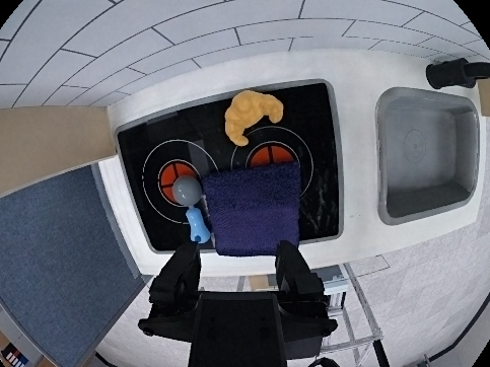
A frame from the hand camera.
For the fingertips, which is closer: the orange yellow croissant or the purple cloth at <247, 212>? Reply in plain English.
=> The purple cloth — that one's closer.
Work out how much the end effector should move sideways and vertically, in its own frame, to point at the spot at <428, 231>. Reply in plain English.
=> The gripper should go 29.9cm right and 4.6cm down.
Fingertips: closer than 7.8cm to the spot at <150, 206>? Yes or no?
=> no
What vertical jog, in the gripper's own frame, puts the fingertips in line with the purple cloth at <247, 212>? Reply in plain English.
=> It's 1.6cm down.
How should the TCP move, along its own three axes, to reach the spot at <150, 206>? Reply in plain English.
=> Shift 11.7cm left, 2.5cm down and 11.2cm forward.
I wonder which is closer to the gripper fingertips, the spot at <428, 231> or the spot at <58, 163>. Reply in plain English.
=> The spot at <58, 163> is nearer.
